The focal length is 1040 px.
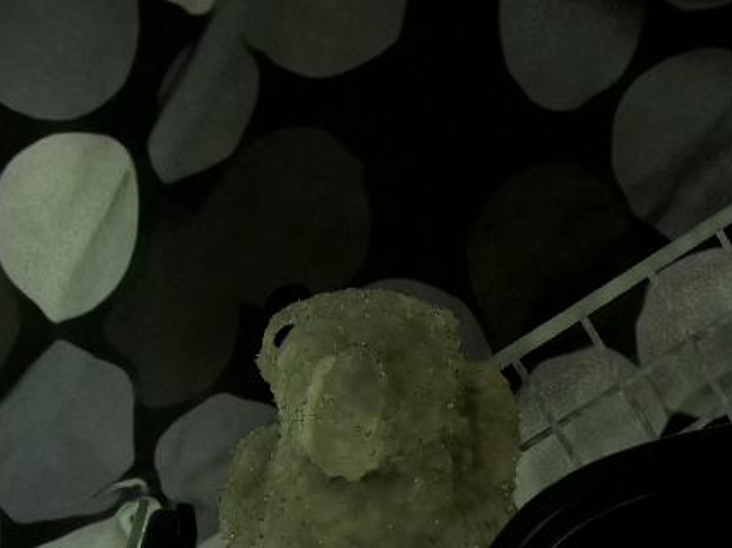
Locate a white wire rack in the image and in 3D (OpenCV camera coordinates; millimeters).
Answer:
(630, 281), at (88, 3, 352)

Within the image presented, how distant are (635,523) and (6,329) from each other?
390 millimetres

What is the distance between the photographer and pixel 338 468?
0.270 meters

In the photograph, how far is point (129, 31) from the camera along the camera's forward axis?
450 mm

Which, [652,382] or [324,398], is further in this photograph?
[652,382]

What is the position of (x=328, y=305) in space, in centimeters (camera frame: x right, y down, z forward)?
(-1.1, 0.9, 30.1)

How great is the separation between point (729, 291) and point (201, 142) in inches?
10.62

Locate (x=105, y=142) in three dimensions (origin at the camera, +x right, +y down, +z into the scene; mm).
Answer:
(-116, -58, 463)

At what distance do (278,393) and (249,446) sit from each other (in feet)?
0.126

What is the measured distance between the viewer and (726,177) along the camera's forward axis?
0.505 metres

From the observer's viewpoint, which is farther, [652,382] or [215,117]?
[652,382]

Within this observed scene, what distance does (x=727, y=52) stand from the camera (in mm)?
489

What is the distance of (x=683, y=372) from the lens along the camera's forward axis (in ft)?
1.707

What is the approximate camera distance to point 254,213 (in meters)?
0.478

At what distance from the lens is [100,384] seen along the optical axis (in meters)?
0.476

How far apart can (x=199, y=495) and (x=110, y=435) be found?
0.179 feet

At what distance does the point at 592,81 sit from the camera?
0.490 meters
